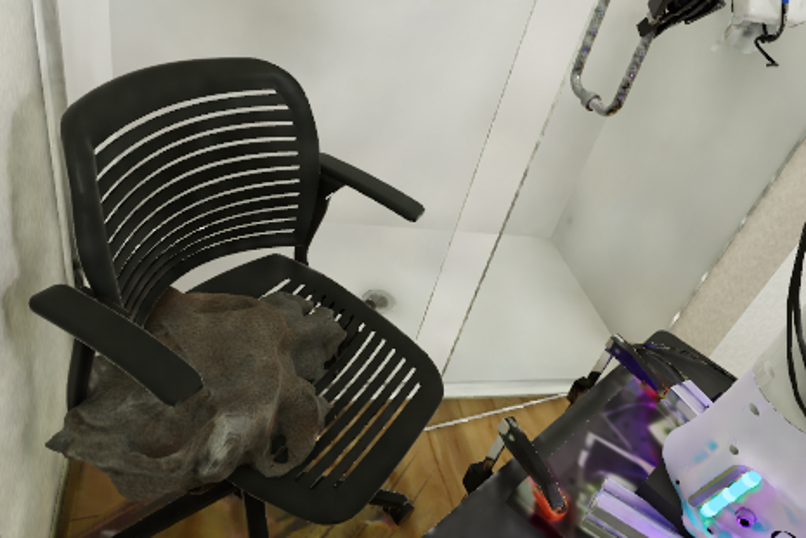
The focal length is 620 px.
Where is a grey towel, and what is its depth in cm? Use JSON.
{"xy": [151, 443], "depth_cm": 84.5}
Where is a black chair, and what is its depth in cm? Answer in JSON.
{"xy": [113, 299], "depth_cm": 78.7}
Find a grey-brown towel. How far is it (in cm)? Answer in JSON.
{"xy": [257, 353], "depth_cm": 91.9}
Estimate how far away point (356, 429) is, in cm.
97.9
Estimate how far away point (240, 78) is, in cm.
95.1
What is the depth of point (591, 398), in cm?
80.8
